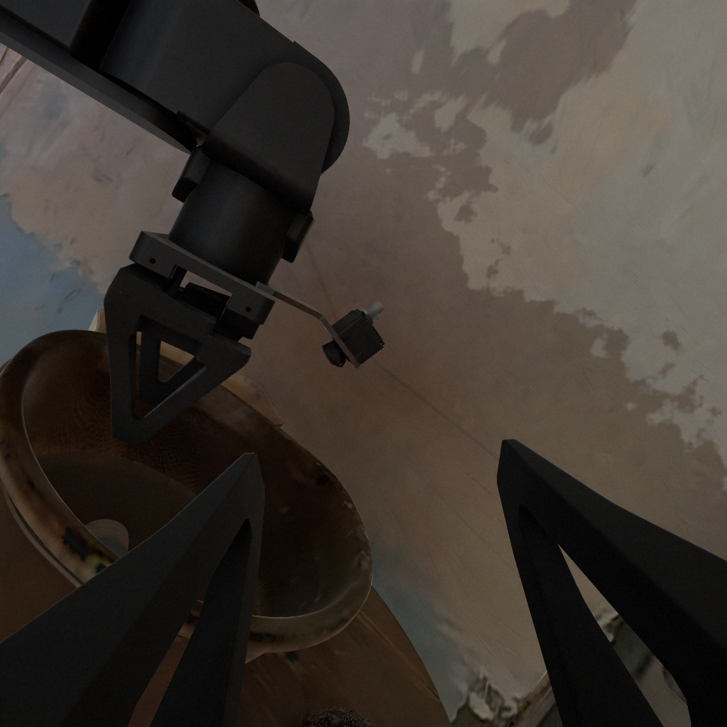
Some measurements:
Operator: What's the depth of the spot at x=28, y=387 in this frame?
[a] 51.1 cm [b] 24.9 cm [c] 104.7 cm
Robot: [b] 24.9 cm
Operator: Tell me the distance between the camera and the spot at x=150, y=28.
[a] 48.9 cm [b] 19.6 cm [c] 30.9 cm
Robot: [b] 19.6 cm
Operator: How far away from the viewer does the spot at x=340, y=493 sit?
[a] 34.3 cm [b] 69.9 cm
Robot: [a] 34.3 cm
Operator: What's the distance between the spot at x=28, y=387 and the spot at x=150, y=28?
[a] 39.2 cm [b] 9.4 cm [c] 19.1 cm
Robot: [c] 19.1 cm
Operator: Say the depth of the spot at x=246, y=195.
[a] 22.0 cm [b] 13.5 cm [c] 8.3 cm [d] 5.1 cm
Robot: [a] 22.0 cm
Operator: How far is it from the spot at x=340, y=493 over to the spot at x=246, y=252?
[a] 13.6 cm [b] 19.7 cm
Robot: [b] 19.7 cm
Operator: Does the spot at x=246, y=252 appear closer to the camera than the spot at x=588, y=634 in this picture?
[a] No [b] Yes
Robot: [a] No
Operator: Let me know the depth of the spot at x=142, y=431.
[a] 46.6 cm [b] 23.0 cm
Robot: [b] 23.0 cm
